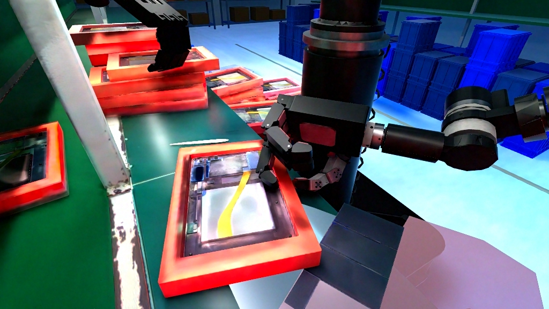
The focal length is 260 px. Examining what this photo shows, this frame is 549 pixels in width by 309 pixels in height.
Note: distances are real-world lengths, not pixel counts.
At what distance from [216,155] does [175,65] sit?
0.342 m

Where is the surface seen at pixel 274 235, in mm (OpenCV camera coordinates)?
(0, 125, 397)

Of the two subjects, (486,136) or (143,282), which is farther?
(486,136)

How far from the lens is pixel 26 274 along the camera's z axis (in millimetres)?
375

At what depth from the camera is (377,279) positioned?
0.364 metres

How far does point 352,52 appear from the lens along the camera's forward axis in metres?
0.486

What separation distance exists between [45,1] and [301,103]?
387mm

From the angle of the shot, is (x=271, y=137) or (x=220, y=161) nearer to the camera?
(x=271, y=137)

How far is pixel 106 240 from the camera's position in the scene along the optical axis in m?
0.425

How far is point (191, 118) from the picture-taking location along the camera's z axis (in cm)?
79.7

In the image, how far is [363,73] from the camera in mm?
502

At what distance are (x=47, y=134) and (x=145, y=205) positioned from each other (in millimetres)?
386

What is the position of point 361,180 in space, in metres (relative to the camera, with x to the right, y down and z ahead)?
(0.363, 0.108, 1.072)

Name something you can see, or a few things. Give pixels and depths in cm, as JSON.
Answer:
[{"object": "red tray", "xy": [37, 194], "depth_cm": 47.7}, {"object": "chipped white rail", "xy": [128, 276], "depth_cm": 36.6}]

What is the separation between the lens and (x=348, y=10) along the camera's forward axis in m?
0.464

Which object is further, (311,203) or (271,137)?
(311,203)

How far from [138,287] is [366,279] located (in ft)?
1.043

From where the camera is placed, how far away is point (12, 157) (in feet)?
1.868
